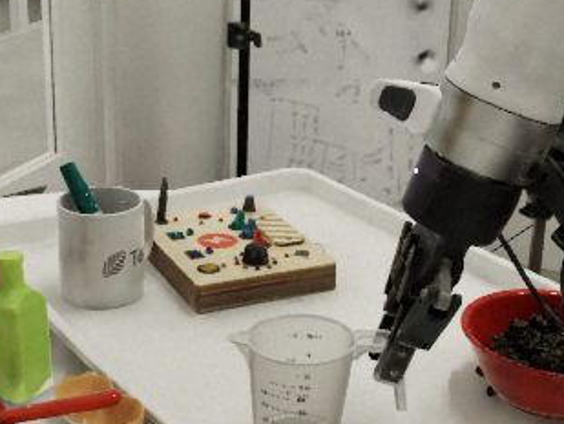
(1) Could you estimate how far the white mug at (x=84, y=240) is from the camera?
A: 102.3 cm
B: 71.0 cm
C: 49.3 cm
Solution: A
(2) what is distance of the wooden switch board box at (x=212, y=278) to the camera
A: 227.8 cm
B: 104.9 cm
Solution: B
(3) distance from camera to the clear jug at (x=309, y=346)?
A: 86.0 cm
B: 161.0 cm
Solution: A
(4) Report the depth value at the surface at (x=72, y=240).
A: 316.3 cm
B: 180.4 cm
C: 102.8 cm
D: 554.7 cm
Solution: C
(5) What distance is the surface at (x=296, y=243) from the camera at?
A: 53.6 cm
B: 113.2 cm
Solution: B
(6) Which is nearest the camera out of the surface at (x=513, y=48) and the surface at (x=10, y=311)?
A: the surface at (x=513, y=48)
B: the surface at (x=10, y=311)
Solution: A
